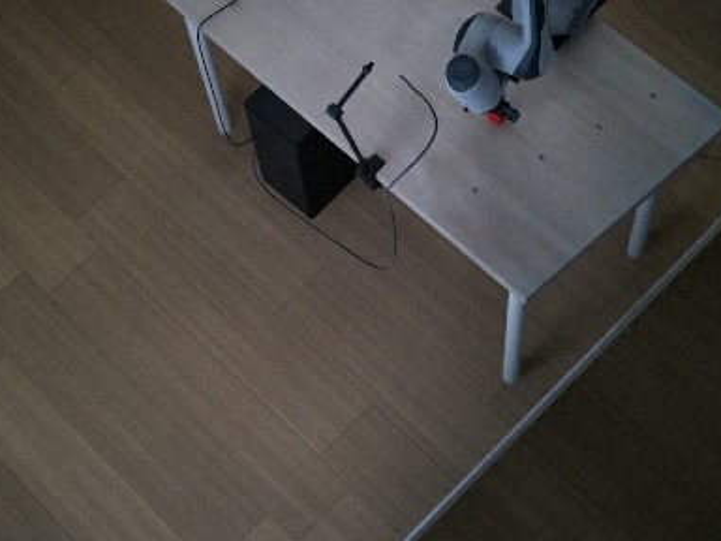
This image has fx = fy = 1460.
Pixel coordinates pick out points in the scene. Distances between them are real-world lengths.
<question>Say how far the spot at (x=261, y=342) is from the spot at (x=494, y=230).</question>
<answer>3.1 feet</answer>
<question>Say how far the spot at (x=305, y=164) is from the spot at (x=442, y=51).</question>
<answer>1.8 feet</answer>
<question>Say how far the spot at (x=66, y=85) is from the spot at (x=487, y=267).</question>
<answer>5.4 feet</answer>
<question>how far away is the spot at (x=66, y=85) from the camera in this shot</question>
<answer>13.5 feet</answer>
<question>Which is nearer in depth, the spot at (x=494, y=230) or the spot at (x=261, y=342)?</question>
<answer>the spot at (x=494, y=230)</answer>
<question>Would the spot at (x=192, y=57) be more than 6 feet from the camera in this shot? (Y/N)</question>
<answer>Y</answer>
